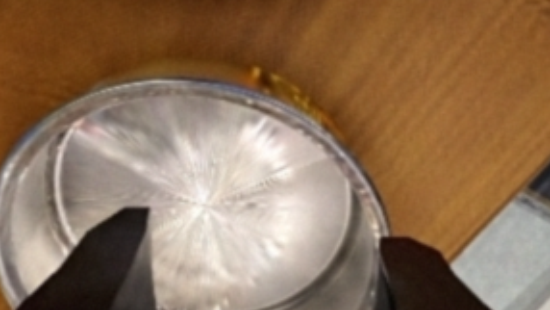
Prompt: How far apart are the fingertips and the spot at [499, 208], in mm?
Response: 83

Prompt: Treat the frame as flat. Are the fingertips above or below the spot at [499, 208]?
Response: below

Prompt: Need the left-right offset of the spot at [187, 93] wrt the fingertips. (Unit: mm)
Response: left: 16

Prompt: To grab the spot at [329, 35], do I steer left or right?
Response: right

